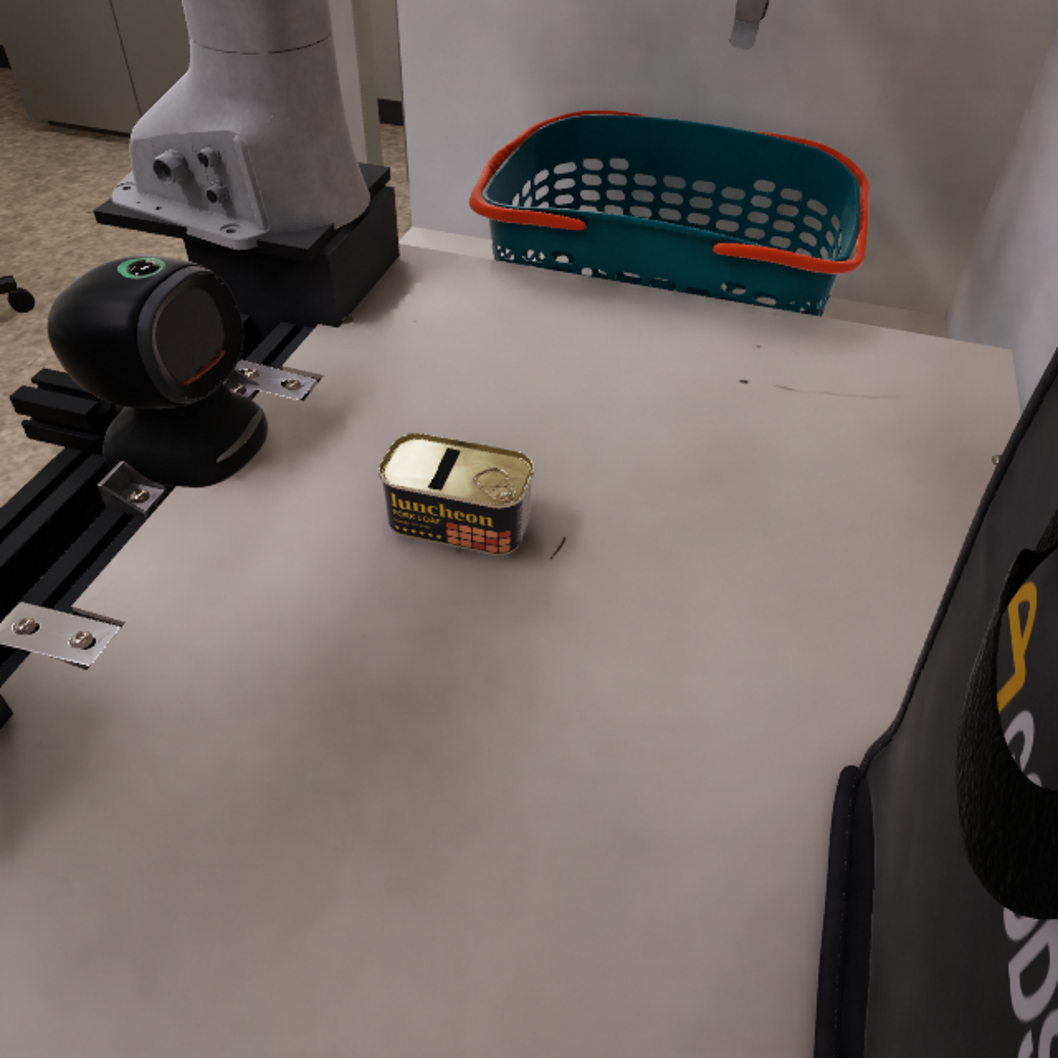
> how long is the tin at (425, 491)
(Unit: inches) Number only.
4.0
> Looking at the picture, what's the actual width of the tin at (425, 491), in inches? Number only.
2.8
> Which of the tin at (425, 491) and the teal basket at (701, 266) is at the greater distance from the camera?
teal basket
